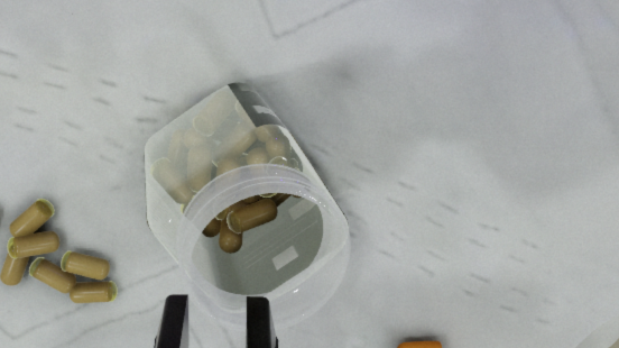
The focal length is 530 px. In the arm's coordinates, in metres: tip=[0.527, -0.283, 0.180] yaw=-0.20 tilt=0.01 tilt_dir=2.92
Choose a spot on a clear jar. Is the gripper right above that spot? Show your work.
Clear jar: at (234, 138)
Where the gripper would land: (225, 197)
Offset right in the image ~ 0.006 m
Offset up in the image ~ 0.047 m
Image right, in the arm's axes = (cos(yaw), sin(yaw)) = (cos(-0.20), sin(-0.20)) = (0.980, -0.199)
Image up, in the arm's axes = (-sin(yaw), cos(yaw)) = (0.199, 0.980)
Move = offset right * image right + offset up * image up = 0.006 * (0.980, -0.199) + 0.047 * (0.199, 0.980) = (0.015, 0.045) m
New position = tip + move = (0.527, -0.283) + (0.015, 0.045) = (0.542, -0.238) m
Distance to move = sqrt(0.015**2 + 0.045**2) = 0.047 m
Lined up (within 0.02 m)? 0.047 >= 0.02, so no
